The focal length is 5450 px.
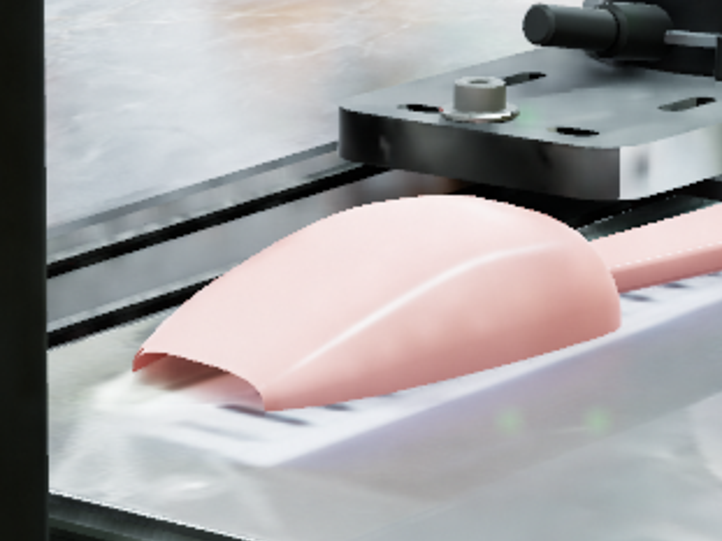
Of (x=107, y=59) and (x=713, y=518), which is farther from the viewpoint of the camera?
(x=107, y=59)

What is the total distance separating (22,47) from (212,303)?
45.5 cm

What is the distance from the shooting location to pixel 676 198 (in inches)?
40.79

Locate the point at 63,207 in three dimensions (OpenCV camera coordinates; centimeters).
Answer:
(-5.7, -1.2, 104.5)

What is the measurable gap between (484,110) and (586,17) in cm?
4.0

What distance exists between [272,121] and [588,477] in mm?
264

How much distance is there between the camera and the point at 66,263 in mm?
1006

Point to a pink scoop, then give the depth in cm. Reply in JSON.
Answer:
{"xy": [393, 277], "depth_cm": 91.5}

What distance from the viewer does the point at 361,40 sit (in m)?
1.188

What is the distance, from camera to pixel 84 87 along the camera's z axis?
114.4cm

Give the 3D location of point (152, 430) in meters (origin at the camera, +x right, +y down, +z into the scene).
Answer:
(-0.034, 0.026, 0.885)

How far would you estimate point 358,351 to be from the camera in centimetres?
90.2

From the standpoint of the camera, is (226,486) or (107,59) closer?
(226,486)

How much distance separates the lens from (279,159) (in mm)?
1083

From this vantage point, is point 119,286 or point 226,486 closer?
point 226,486

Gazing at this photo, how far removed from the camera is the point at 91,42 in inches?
46.66

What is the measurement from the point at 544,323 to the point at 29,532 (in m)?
0.457

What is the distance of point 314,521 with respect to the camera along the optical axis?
2.754ft
